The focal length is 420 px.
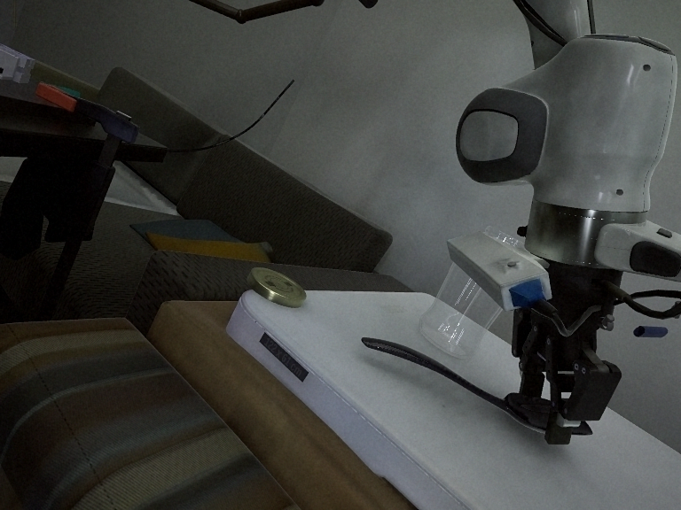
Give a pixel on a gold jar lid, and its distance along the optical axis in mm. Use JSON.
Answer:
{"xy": [262, 284], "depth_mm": 421}

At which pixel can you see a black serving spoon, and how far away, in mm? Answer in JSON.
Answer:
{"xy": [528, 412], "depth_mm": 438}

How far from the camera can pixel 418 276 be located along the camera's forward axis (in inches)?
45.03

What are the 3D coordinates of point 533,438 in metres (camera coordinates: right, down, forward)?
(0.195, 0.186, 0.425)

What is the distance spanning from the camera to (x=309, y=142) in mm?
1373

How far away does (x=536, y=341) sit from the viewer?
0.414 m

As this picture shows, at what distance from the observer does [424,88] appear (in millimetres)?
1184

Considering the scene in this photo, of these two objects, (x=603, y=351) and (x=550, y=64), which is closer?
(x=550, y=64)

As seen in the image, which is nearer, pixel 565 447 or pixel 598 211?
pixel 598 211

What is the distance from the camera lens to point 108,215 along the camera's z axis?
104.9 cm

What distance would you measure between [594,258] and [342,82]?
3.774 ft

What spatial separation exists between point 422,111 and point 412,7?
12.64 inches

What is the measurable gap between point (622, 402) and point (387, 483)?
823 mm

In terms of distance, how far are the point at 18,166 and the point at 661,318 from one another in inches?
52.58

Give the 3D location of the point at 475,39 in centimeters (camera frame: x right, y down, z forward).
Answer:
(36.0, -57.5, 112.1)

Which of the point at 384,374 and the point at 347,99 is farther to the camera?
the point at 347,99

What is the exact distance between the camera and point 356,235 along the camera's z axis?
1026 millimetres

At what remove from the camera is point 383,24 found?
1.270 meters

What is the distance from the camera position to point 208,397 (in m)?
0.362
